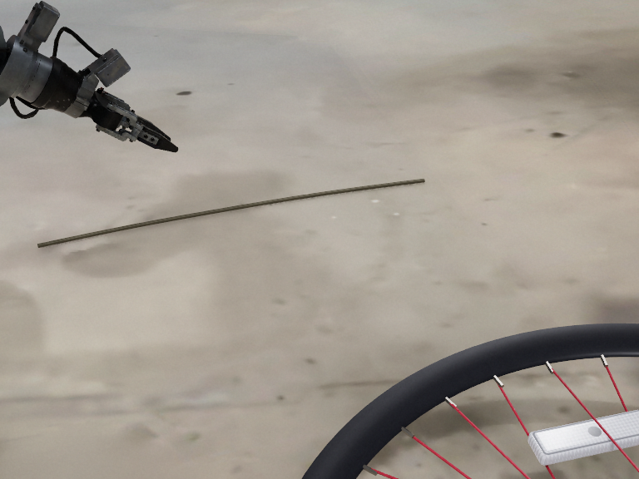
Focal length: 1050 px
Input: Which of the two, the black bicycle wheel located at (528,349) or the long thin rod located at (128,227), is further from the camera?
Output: The long thin rod.
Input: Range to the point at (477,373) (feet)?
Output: Around 2.7 feet.
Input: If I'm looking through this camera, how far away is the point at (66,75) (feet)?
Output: Around 4.4 feet.
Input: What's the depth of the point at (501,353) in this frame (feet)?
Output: Around 2.7 feet.
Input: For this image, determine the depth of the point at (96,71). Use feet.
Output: Around 4.4 feet.
